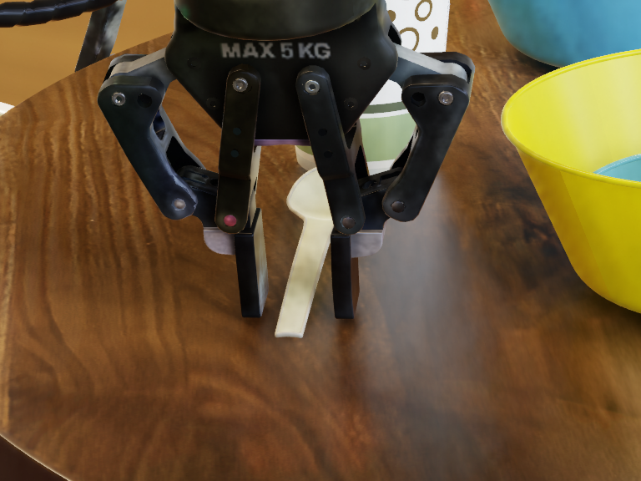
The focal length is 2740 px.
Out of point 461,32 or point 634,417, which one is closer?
point 634,417

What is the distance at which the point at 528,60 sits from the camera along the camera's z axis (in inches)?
51.41

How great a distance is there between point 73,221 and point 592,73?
220 mm

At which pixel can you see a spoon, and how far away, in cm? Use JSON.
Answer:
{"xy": [318, 215], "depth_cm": 111.6}

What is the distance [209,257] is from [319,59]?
0.144m

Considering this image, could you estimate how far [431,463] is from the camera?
0.908 m

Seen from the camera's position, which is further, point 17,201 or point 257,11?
point 17,201

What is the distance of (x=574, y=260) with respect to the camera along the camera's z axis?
1.019 metres

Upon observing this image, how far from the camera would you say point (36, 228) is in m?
1.120

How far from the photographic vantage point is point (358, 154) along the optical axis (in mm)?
1006

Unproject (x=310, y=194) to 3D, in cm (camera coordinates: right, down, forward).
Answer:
(-0.4, -1.9, 112.9)

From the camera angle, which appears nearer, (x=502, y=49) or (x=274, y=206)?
(x=274, y=206)

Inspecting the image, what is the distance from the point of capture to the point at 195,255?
3.567 feet

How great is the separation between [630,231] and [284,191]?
219mm

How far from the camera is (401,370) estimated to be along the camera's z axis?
0.978 metres

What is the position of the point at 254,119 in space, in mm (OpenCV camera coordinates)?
(-23, -43, 975)

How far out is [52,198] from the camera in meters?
1.152

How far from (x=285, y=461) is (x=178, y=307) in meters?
0.140
